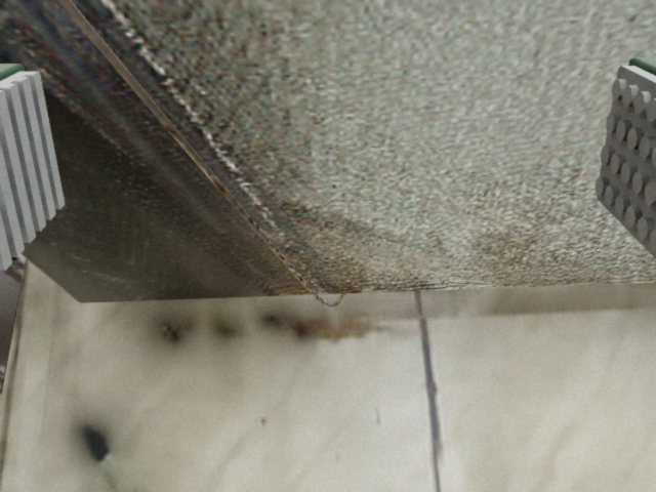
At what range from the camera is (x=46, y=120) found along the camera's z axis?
0.344 ft

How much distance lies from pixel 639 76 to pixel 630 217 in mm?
20

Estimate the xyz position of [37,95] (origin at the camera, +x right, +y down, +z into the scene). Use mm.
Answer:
(-43, -22, 102)

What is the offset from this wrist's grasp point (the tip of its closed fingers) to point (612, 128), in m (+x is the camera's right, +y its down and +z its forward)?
(0.043, 0.006, -0.017)

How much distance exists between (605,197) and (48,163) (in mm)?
87

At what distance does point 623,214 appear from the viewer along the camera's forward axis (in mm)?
101

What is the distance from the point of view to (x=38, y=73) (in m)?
0.102

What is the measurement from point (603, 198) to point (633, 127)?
15 millimetres

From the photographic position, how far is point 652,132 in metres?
0.093

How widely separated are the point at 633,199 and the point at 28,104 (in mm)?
89

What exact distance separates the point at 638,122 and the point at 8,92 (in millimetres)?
88

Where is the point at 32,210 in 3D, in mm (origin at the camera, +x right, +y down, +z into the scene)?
(-44, -5, 101)

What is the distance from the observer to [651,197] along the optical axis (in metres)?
0.091

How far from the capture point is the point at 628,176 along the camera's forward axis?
0.322ft

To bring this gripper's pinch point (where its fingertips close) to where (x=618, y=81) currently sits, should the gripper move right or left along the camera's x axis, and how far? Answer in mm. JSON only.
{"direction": "right", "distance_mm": 43}

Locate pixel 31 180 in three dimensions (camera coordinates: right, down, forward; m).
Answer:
(-0.043, -0.009, 0.099)

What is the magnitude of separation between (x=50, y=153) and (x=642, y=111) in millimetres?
88

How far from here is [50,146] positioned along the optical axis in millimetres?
106

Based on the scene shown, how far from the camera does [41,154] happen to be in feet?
0.338

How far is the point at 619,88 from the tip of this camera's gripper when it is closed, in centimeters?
4.8

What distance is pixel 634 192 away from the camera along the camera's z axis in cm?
9.6
